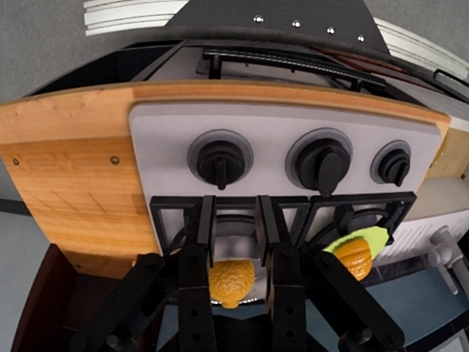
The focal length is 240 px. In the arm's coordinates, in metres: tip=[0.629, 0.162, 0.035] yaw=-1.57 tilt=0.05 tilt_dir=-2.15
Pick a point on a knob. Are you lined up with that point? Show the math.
Knob: at (323, 153)
Spot straight below the gripper: (232, 169)
Error right in the picture ~ 0.068 m
Error up in the picture ~ 0.014 m
Picture right, in the arm's axes = (cos(yaw), sin(yaw)) = (cos(-1.57), sin(-1.57)) = (0.001, -1.000)
Picture up, in the arm's axes = (-sin(yaw), cos(yaw)) = (1.000, 0.001)
Move = error right * picture right + error up * picture up = 0.068 * (0.001, -1.000) + 0.014 * (1.000, 0.001) = (0.014, -0.068) m
Goal = tip + move = (0.629, 0.162) + (0.014, -0.068) = (0.643, 0.094) m
Distance to move = sqrt(0.014**2 + (-0.068)**2) = 0.069 m
Lined up (within 0.02 m)? 0.069 >= 0.02, so no
